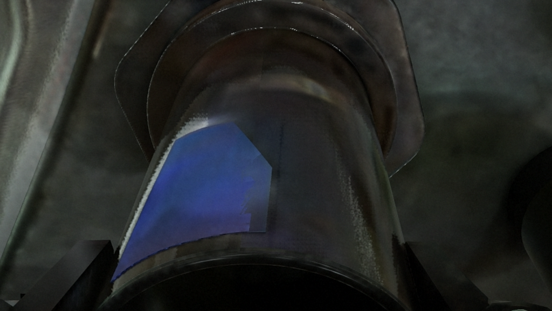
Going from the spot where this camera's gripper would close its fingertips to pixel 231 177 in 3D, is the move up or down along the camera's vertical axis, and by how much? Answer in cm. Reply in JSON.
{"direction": "up", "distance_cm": 2.2}

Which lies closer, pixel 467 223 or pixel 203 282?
pixel 203 282

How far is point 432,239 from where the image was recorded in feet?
0.881

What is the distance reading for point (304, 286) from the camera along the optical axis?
17.5 cm

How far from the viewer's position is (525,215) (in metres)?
0.239

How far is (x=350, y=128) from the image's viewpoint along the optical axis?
145 mm

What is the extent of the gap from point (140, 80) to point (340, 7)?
6.9 cm

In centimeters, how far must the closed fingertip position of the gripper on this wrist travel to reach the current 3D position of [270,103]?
3.8

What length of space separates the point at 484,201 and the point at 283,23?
0.126m

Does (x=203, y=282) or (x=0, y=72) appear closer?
(x=203, y=282)

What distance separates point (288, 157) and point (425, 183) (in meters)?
0.147

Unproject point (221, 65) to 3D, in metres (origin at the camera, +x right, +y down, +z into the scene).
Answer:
(-0.015, -0.024, 0.169)

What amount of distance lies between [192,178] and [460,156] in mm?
160

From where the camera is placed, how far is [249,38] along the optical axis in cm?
18.2

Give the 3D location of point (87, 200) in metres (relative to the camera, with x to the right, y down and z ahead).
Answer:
(-0.078, 0.019, 0.260)

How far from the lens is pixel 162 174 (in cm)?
12.8

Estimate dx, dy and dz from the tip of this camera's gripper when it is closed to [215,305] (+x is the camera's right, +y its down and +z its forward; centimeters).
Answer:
(-1.2, 1.4, 2.9)

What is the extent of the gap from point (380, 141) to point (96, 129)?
0.366 ft

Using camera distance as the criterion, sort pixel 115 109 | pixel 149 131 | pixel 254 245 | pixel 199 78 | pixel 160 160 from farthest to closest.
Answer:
1. pixel 115 109
2. pixel 149 131
3. pixel 199 78
4. pixel 160 160
5. pixel 254 245

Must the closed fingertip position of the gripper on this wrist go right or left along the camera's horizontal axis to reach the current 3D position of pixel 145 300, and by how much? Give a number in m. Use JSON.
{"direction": "left", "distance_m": 0.027}

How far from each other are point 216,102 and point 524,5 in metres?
0.133

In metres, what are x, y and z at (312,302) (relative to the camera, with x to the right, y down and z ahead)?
(0.010, 0.040, 0.169)

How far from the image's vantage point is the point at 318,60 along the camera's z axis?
0.172m

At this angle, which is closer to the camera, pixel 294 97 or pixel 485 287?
pixel 294 97

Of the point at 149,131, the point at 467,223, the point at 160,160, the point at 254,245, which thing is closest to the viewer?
the point at 254,245

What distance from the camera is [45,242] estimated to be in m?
0.269

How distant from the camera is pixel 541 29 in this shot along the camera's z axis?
226 millimetres
